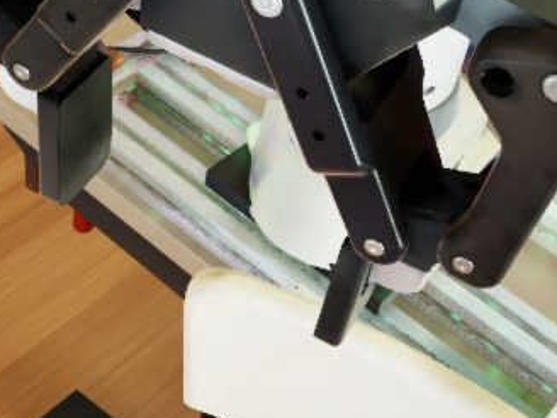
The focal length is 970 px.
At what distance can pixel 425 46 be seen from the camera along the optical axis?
1.854ft

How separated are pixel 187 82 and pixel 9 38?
615 millimetres

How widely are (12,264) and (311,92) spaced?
4.960 feet

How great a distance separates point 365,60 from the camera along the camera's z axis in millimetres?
170

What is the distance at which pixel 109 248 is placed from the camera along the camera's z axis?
165.8cm

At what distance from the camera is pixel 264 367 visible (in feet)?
1.73

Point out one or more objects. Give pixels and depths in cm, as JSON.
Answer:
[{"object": "white chair", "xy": [301, 403], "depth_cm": 53.2}]

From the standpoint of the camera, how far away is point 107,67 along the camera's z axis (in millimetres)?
232

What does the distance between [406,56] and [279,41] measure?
3.6 centimetres

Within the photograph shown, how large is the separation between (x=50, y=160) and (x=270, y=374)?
1.036 feet

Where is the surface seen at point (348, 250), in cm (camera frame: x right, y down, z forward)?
(1.5, 0.9, 20.3)

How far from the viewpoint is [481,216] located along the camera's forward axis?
175 mm

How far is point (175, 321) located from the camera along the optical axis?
1.58 m

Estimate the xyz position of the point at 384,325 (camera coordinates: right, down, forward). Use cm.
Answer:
(7.7, 8.4, 69.7)

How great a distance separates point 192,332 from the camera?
0.52 m
